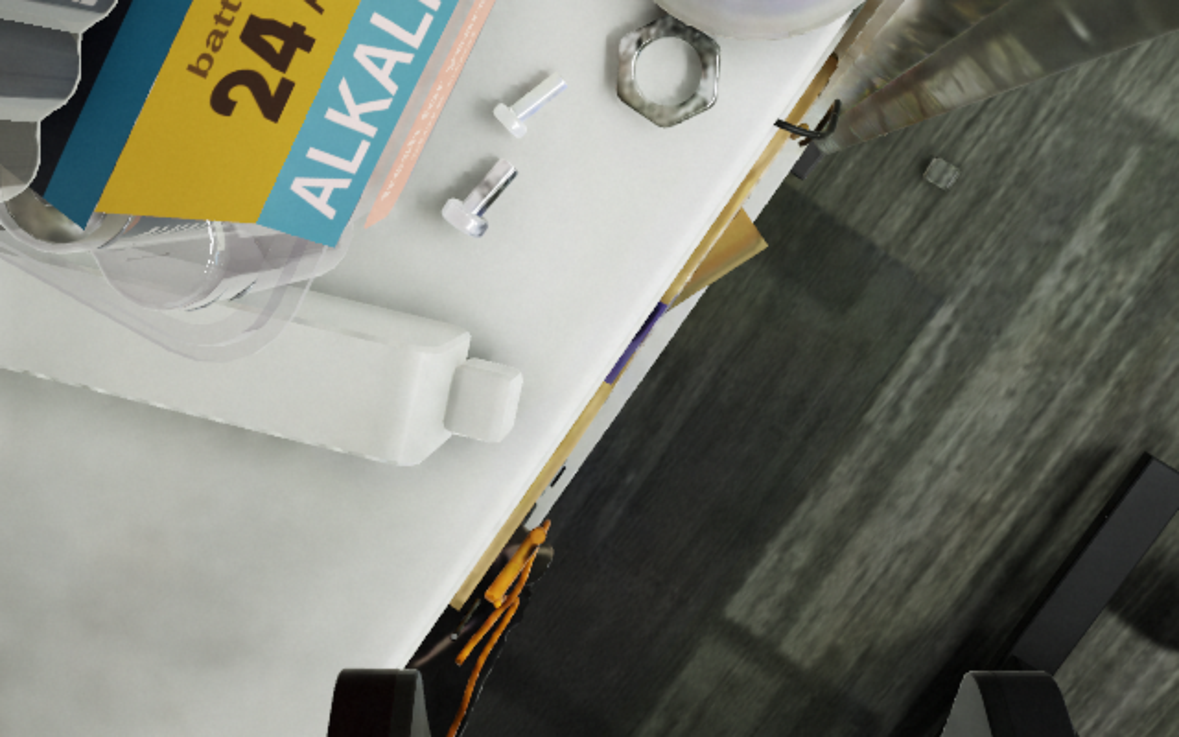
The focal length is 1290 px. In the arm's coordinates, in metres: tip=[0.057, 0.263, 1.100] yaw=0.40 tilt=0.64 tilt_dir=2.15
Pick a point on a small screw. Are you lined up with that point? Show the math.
Small screw: at (516, 118)
Where the gripper would land if it went straight down: (752, 224)
Offset right in the picture ≈ -0.029 m
Offset up in the picture ≈ 0.055 m
Picture right, in the arm's axes = (cos(yaw), sin(yaw)) = (cos(0.40), sin(0.40)) = (0.921, 0.389)
Picture up, in the arm's axes = (-sin(yaw), cos(yaw)) = (-0.389, 0.921)
Move = offset right × picture right + offset up × picture up = -0.029 × (0.921, 0.389) + 0.055 × (-0.389, 0.921) = (-0.048, 0.039) m
Target = tip + move = (0.057, 0.263) + (-0.048, 0.039) = (0.009, 0.302) m
Length of the move = √((-0.048)² + 0.039²) = 0.062 m
Lined up (within 0.02 m)? 0.062 ≥ 0.02, so no
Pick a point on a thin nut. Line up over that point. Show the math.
Thin nut: at (688, 107)
Where the gripper would land if it went straight down: (752, 224)
Offset right in the picture ≈ -0.005 m
Offset up in the picture ≈ 0.057 m
Picture right, in the arm's axes = (cos(yaw), sin(yaw)) = (cos(0.40), sin(0.40)) = (0.921, 0.389)
Picture up, in the arm's axes = (-sin(yaw), cos(yaw)) = (-0.389, 0.921)
Move = offset right × picture right + offset up × picture up = -0.005 × (0.921, 0.389) + 0.057 × (-0.389, 0.921) = (-0.027, 0.051) m
Target = tip + move = (0.057, 0.263) + (-0.027, 0.051) = (0.030, 0.314) m
Length of the move = √((-0.027)² + 0.051²) = 0.058 m
Lined up before the move (within 0.02 m)? 0.058 ≥ 0.02, so no
